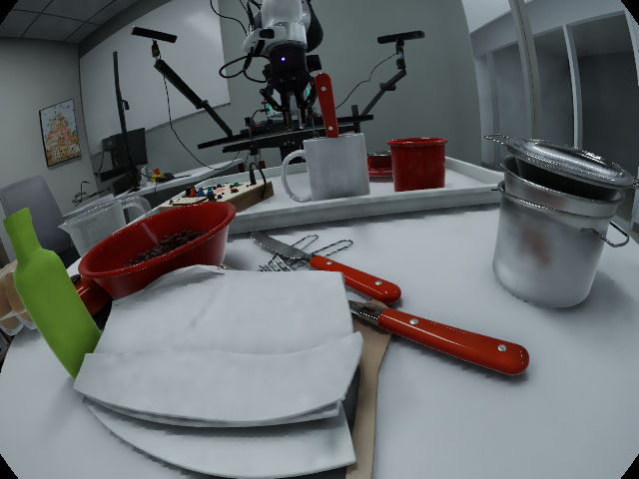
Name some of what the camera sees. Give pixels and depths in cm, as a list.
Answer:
- white napkin (172, 373): 9.9 cm
- red handled utensil (488, 347): 10.2 cm
- green bottle (35, 287): 8.9 cm

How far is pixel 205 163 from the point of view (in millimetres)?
2096

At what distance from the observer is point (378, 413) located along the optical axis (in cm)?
9.8

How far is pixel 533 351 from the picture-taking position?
0.336ft

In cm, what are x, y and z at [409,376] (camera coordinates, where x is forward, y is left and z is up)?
(11.3, -4.4, -6.8)

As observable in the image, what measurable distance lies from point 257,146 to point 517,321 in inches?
32.47

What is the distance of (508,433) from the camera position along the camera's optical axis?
0.228ft

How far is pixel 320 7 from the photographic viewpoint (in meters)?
1.51

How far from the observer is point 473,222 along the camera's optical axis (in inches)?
10.58

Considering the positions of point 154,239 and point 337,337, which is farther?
point 154,239

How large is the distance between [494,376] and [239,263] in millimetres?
233

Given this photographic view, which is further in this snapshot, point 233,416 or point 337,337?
point 337,337

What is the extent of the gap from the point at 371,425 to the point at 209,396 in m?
0.07

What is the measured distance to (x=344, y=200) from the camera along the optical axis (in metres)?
0.30

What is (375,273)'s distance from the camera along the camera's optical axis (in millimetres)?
206

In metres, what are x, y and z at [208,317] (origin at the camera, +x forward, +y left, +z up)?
(0.134, 0.062, -0.044)

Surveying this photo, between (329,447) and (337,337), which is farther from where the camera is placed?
(337,337)

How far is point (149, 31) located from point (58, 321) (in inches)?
38.70
